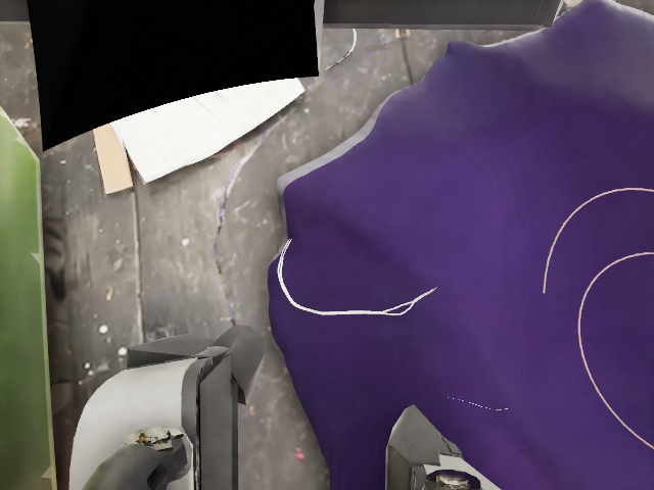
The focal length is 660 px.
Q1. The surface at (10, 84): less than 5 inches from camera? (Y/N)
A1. N

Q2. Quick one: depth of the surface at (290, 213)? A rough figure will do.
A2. around 9 inches

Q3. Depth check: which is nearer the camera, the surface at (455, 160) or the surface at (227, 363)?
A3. the surface at (227, 363)

